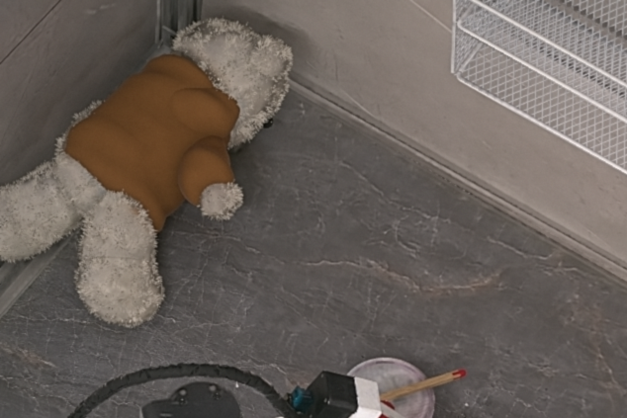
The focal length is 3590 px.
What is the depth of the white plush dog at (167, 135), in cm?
343.7
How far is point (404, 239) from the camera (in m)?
3.34
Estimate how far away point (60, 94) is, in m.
3.34
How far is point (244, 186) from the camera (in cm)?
335.3
